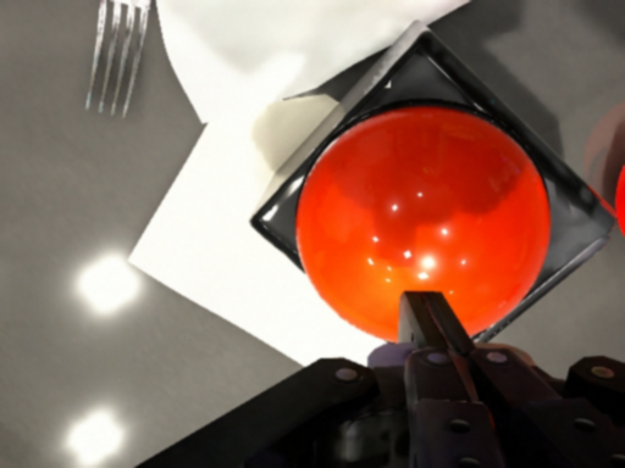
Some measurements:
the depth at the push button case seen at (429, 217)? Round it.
About 0.20 metres.

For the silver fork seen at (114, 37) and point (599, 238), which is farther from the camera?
The silver fork seen at (114, 37).

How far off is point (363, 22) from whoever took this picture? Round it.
About 0.29 metres.

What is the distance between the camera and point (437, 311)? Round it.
About 0.15 metres.

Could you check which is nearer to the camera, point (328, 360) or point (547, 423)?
Point (547, 423).

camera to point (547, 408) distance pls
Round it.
About 0.10 metres.

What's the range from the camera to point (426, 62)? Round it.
About 0.22 metres.

